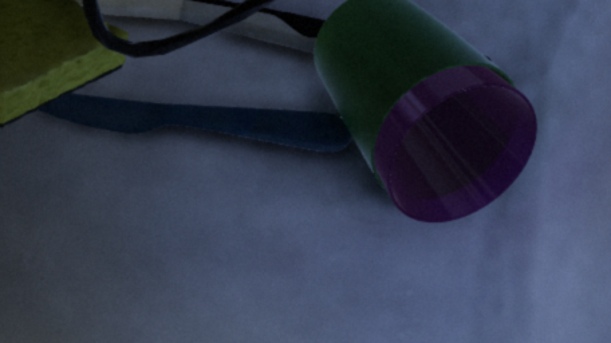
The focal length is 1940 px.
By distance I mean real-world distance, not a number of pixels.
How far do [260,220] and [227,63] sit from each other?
10.8 cm

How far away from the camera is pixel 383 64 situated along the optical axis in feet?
2.910

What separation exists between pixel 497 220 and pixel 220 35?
0.176 m

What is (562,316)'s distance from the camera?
30.77 inches

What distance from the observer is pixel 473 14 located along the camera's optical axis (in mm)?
1000

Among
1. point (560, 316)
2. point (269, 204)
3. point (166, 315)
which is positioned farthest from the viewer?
point (269, 204)

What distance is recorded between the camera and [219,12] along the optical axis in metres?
0.978

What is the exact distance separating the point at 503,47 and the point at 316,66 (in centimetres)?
10.8

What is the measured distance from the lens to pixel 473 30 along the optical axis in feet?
3.280

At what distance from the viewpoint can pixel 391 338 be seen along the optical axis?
849 millimetres

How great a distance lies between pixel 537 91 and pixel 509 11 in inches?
2.08

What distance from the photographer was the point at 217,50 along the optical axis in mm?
970

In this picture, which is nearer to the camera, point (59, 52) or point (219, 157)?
point (59, 52)

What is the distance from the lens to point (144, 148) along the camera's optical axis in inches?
35.85

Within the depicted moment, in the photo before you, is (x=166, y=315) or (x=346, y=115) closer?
(x=166, y=315)

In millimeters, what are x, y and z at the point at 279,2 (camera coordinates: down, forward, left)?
(-87, 1001, 13)

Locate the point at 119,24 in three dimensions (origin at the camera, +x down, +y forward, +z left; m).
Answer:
(-0.073, 0.972, 0.093)
